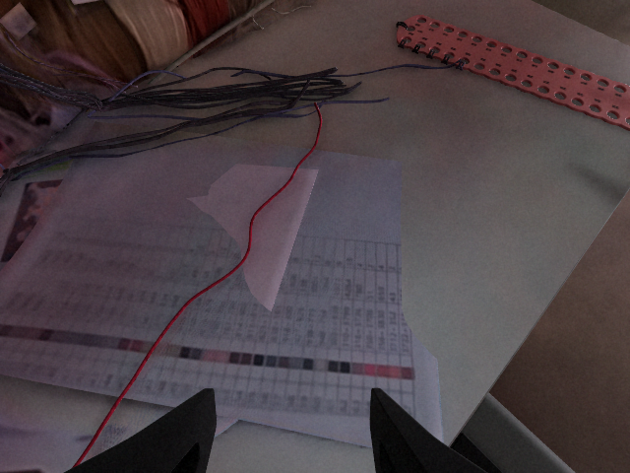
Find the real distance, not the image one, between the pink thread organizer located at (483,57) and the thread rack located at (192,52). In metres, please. 0.29 m
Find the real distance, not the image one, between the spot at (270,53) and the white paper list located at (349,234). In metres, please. 0.22 m
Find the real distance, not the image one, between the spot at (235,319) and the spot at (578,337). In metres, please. 1.33 m
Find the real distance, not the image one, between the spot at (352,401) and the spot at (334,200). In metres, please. 0.14 m
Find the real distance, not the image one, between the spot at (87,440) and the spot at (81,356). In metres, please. 0.05 m
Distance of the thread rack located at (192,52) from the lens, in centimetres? 31 cm
